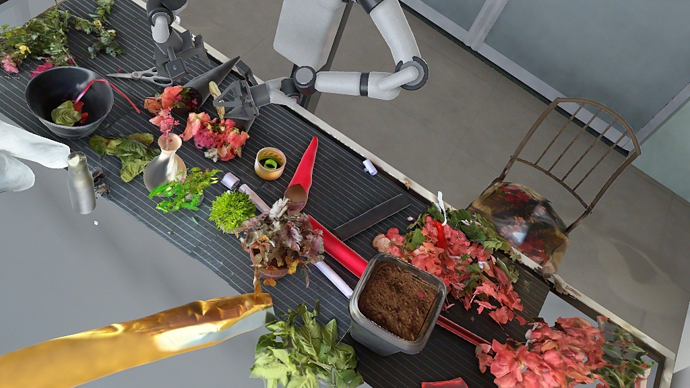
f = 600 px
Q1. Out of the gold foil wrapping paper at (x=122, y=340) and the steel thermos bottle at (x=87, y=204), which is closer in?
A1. the gold foil wrapping paper

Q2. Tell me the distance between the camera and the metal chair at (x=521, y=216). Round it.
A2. 2.4 m

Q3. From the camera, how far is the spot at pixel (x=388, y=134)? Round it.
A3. 3.2 m

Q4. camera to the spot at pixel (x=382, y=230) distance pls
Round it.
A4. 1.8 m

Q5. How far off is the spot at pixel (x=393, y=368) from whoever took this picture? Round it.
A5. 1.5 m

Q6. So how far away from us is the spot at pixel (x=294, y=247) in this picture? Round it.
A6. 1.5 m

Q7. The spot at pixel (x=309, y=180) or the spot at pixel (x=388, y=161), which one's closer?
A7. the spot at pixel (x=309, y=180)

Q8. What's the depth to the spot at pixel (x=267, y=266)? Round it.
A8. 1.5 m

